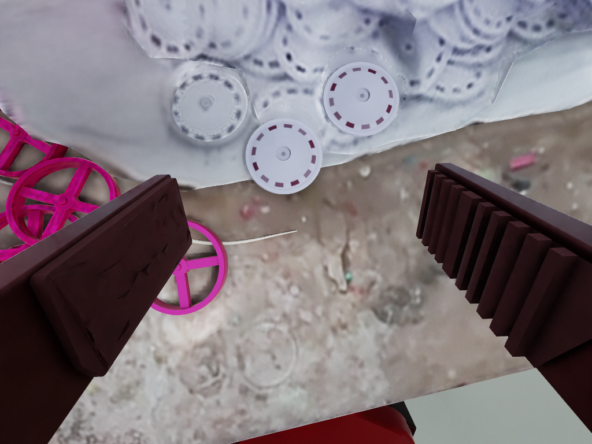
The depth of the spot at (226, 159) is 18.3 centimeters.
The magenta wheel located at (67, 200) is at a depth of 17.6 centimeters.
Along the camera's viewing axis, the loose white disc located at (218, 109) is 17.8 centimeters out.
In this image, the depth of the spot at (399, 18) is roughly 16.7 centimeters.
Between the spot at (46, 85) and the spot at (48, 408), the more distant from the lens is the spot at (46, 85).
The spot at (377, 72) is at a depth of 18.4 centimeters.
